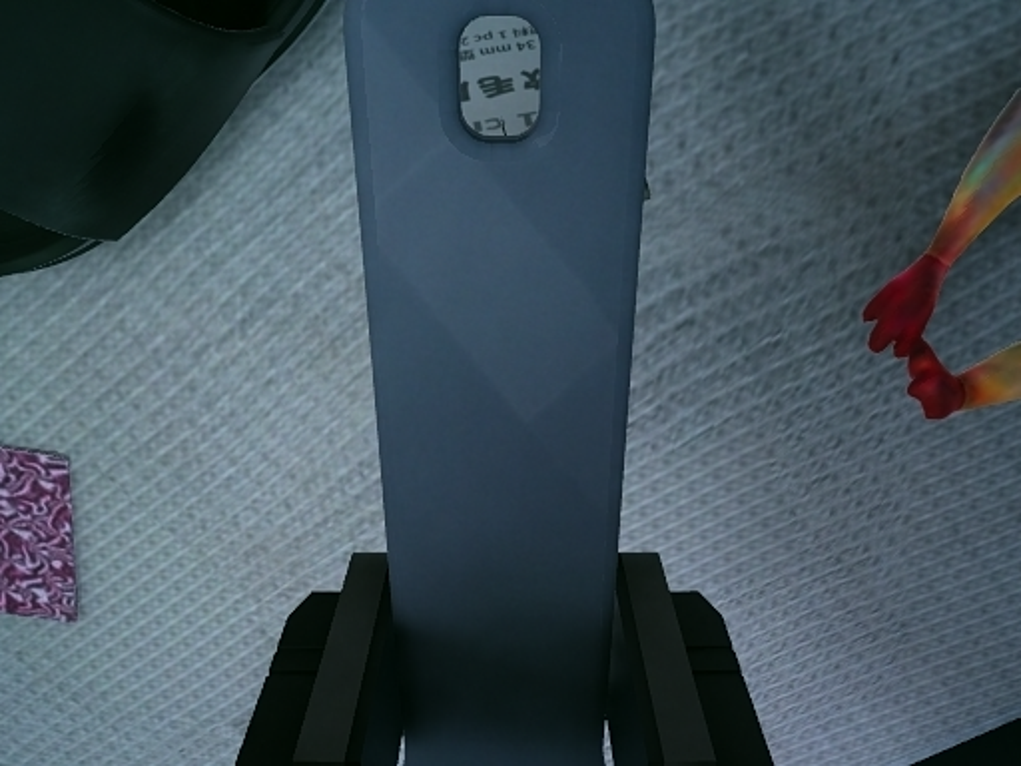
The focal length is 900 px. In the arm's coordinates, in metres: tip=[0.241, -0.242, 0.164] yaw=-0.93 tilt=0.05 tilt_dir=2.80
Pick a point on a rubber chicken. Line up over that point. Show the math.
Rubber chicken: at (946, 389)
Where the gripper would land: (533, 202)
Error right in the image ~ 0.116 m
Error up in the image ~ -0.030 m
Image right, in the arm's axes = (cos(yaw), sin(yaw)) = (cos(-0.93), sin(-0.93)) = (0.598, -0.802)
Image up, in the arm's axes = (-sin(yaw), cos(yaw)) = (0.802, 0.598)
Move = error right * image right + error up * image up = 0.116 * (0.598, -0.802) + (-0.030) * (0.802, 0.598) = (0.045, -0.111) m
New position = tip + move = (0.241, -0.242) + (0.045, -0.111) = (0.286, -0.353) m
Distance to move = sqrt(0.045**2 + (-0.111)**2) = 0.120 m
Lined up already (within 0.02 m)? 0.120 >= 0.02, so no
